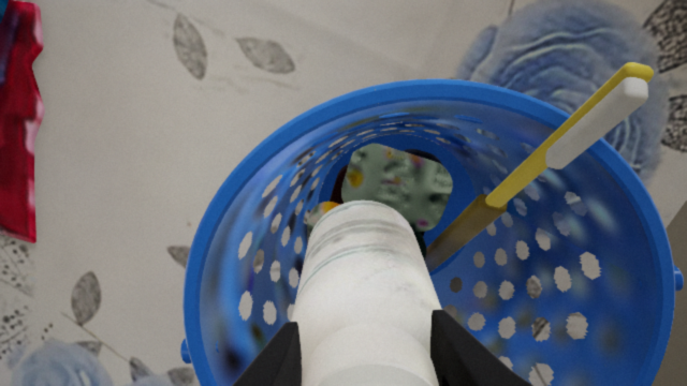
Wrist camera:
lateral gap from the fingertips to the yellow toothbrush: Right: 5 centimetres
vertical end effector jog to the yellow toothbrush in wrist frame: Up: 6 centimetres
